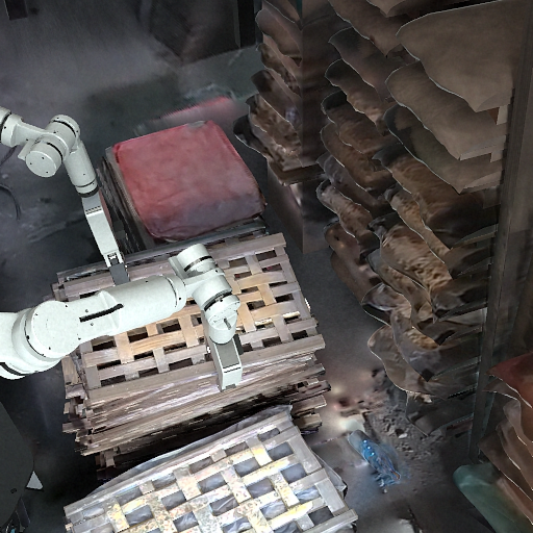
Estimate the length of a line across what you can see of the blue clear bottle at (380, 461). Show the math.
Real size ≈ 16.7 cm
Opposite edges: (352, 433), (399, 479)
Apparent size = √((399 - 352)² + (479 - 433)²) = 66 px
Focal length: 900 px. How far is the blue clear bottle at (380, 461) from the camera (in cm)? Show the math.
Distance from the camera = focal length × real size / apparent size = 900 × 16.7 / 66 = 227.7 cm
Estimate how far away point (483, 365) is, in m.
2.014
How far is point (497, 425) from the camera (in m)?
1.973
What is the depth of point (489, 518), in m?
1.860
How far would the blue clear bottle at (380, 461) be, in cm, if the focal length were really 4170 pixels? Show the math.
Distance from the camera = focal length × real size / apparent size = 4170 × 16.7 / 66 = 1055.1 cm
